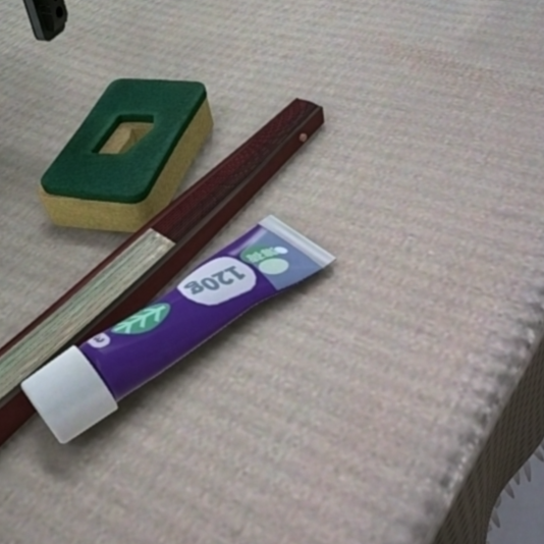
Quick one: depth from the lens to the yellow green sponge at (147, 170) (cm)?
41.2
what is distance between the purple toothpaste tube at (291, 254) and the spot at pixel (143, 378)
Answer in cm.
10.2
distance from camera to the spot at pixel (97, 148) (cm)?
43.8
